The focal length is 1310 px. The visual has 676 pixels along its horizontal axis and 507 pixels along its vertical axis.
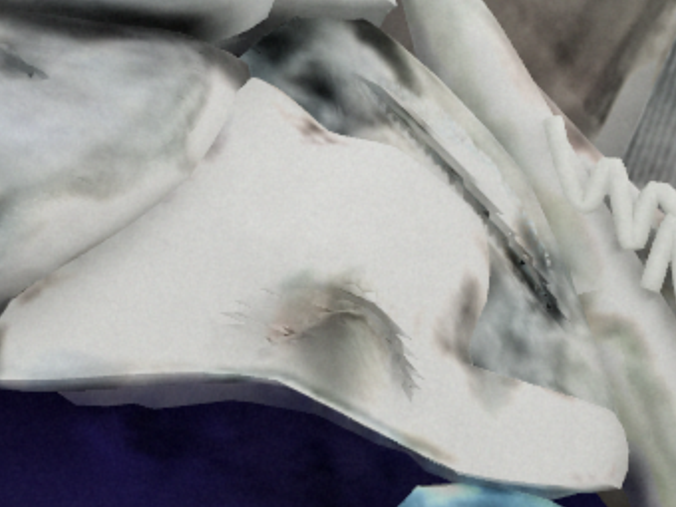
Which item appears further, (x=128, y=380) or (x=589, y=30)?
(x=589, y=30)

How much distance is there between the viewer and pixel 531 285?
11.13 inches

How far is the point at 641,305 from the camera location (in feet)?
0.922

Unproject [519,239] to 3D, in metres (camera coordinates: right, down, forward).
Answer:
(0.039, -0.003, 0.278)

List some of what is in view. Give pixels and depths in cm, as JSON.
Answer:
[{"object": "white cloth", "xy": [362, 261], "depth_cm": 22.1}]

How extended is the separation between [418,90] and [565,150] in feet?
0.131

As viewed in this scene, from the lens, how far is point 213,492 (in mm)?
297

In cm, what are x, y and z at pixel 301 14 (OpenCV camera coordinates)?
(-0.7, -4.7, 25.8)

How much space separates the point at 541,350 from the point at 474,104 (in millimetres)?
65

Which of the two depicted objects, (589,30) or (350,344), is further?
(589,30)

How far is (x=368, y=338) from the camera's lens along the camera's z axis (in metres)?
0.221

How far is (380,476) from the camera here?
322 millimetres

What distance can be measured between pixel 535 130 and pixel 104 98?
0.122 metres

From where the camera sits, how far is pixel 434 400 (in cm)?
22.1

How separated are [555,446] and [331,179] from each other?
0.063 metres

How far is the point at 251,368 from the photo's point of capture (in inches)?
7.98

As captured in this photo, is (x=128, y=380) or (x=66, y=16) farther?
(x=66, y=16)

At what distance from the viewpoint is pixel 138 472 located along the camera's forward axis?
29.3cm
